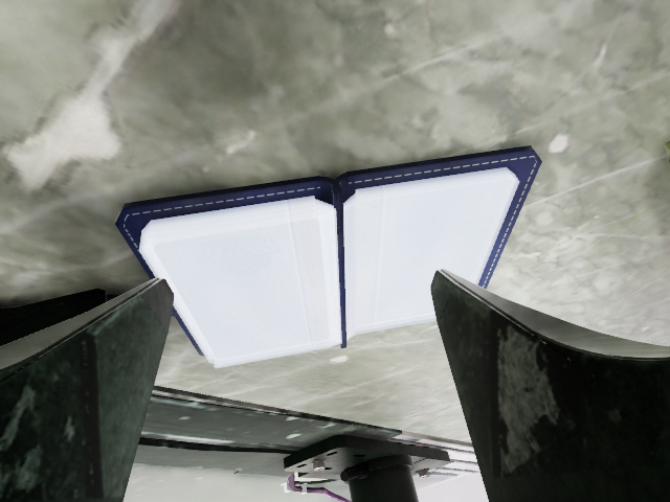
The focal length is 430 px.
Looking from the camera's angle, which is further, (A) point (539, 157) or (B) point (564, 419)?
(A) point (539, 157)

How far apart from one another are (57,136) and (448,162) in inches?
4.46

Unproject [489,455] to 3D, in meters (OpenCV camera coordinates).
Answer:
(0.040, 0.053, 0.110)

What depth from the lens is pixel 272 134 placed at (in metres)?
0.12

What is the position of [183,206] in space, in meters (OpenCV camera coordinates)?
(-0.047, -0.014, 0.134)

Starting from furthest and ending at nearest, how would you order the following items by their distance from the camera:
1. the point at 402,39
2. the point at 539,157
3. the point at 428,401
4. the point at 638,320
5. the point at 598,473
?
the point at 428,401
the point at 638,320
the point at 539,157
the point at 402,39
the point at 598,473

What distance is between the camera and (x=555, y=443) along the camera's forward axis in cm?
7.9

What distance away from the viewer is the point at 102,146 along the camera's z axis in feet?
0.38

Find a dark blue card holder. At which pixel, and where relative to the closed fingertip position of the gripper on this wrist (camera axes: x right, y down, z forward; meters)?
(382, 252), offset (0.030, -0.005, 0.021)

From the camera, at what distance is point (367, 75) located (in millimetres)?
114

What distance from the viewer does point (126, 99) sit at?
0.11m

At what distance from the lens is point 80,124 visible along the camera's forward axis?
11.0cm

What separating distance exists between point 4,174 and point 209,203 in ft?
0.18

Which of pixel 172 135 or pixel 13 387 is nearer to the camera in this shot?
pixel 13 387

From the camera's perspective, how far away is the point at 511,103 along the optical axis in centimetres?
12.9

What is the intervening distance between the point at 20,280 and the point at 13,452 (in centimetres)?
9.7

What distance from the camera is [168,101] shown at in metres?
0.11

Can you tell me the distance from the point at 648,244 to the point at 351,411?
221 mm
